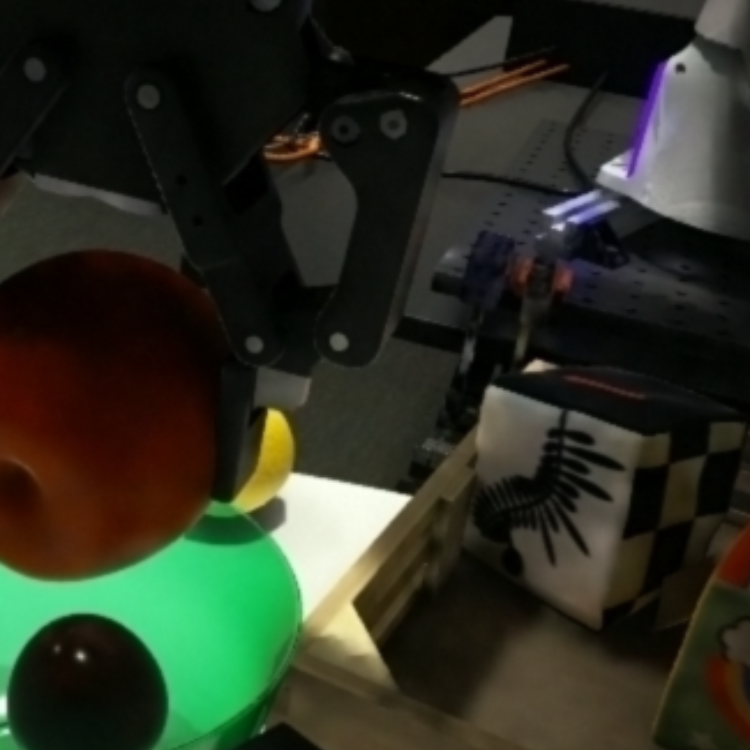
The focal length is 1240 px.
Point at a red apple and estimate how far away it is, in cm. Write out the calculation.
Location: (24, 428)
Opposite edges: (52, 581), (93, 249)
Apparent size = √((93 - 52)² + (581 - 249)²) = 335 px
Real size ≈ 7.7 cm
Distance from the camera = focal length · real size / apparent size = 1240 · 7.7 / 335 = 28.5 cm
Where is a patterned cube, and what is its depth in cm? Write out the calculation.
Location: (578, 518)
Opposite edges: (565, 617), (627, 371)
Apparent size = √((627 - 565)² + (617 - 371)²) = 254 px
Real size ≈ 10.8 cm
Distance from the camera = focal length · real size / apparent size = 1240 · 10.8 / 254 = 52.7 cm
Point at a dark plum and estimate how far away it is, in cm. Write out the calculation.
Location: (56, 695)
Opposite edges: (6, 692), (167, 692)
Apparent size = 167 - 6 = 161 px
Real size ≈ 5.0 cm
Distance from the camera = focal length · real size / apparent size = 1240 · 5.0 / 161 = 38.5 cm
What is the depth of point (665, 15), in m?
1.278
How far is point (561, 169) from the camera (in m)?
0.978
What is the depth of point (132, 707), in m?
0.378
